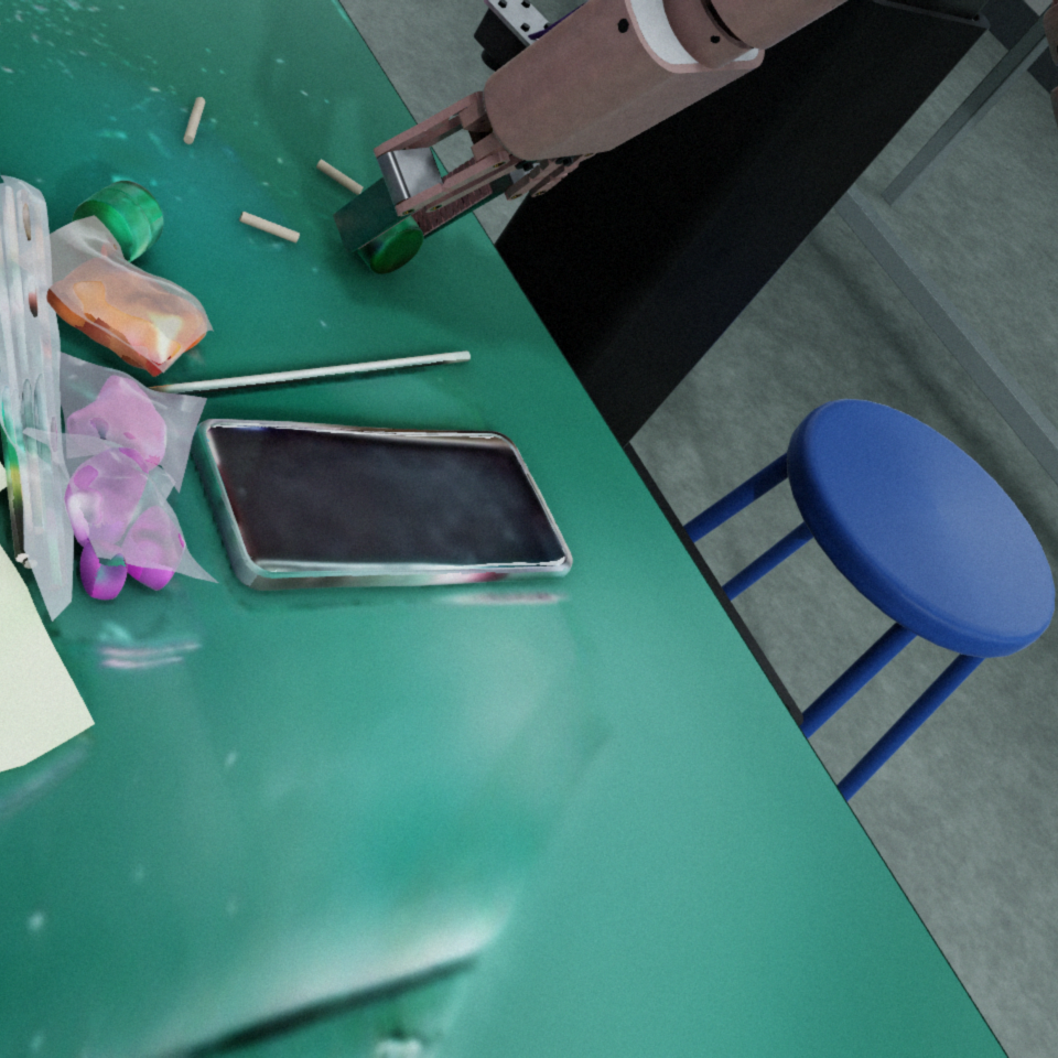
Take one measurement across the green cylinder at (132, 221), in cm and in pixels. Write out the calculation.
Physical size ≈ 3.5 cm
Endpoints: (93, 194), (158, 240)
Size in the image = √((158 - 93)² + (240 - 194)²) = 80 px
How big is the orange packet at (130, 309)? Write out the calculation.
Physical size ≈ 7.3 cm
Endpoints: (42, 238), (183, 352)
Size in the image = √((183 - 42)² + (352 - 238)²) = 181 px
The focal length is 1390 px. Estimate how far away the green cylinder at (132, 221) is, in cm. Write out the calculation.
Distance = focal length · physical size / size in the image = 1390 · 3.5 / 80 = 60.8 cm
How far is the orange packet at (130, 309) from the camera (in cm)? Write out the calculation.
Distance = focal length · physical size / size in the image = 1390 · 7.3 / 181 = 56.1 cm
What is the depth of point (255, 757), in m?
0.49
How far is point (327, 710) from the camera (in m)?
0.52
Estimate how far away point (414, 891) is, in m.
0.48
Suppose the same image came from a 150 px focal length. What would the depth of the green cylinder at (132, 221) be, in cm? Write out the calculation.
Distance = focal length · physical size / size in the image = 150 · 3.5 / 80 = 6.6 cm
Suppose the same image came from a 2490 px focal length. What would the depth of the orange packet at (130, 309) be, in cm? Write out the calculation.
Distance = focal length · physical size / size in the image = 2490 · 7.3 / 181 = 100.4 cm
